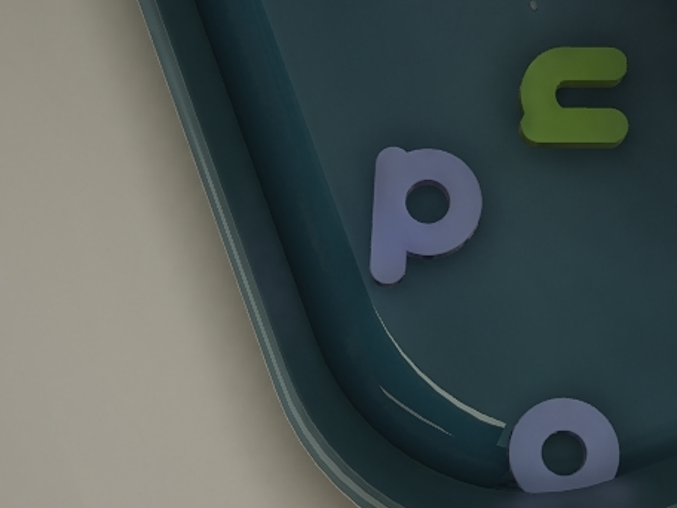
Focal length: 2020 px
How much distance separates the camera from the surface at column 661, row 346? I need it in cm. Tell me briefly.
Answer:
Looks like 47.0 centimetres.
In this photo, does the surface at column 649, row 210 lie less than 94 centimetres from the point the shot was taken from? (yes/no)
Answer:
yes
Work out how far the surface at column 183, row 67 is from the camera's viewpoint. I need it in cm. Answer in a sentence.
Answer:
It's roughly 42.8 centimetres from the lens.
